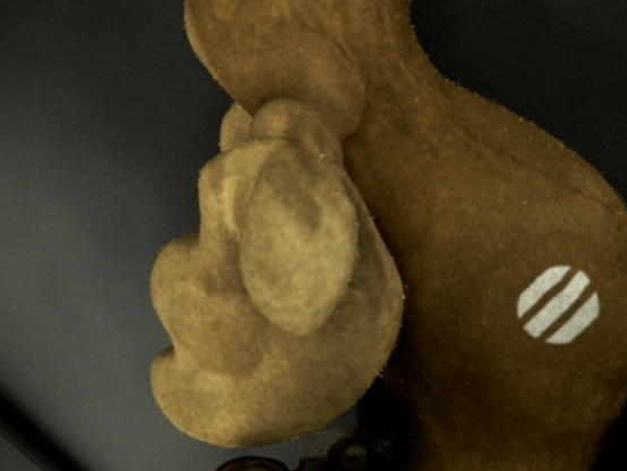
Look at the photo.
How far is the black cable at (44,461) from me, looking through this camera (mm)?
The depth is 207 millimetres.
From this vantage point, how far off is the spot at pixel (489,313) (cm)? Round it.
It's about 12 centimetres away.
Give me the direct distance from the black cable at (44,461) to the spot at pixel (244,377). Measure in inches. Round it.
My estimate is 5 inches.
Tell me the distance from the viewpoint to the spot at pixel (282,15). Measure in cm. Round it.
Around 11 centimetres.
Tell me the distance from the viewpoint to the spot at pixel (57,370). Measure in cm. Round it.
That's 21 centimetres.
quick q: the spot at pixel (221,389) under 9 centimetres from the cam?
Nope.
